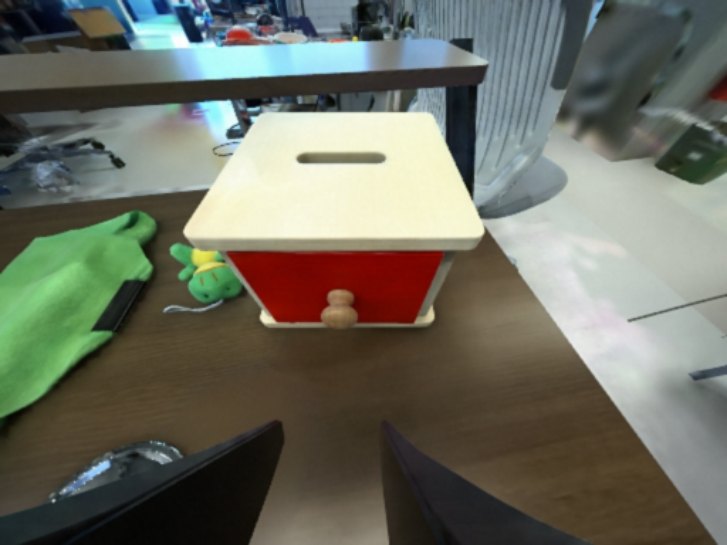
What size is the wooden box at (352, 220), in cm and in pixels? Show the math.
Real size ≈ 14.7 cm
Edge pixels: (189, 220), (481, 220)
Size in pixels = 481 - 189 = 292 px
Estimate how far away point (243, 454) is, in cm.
6.2
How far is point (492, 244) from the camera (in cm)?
25.6
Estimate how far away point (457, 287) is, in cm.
22.2
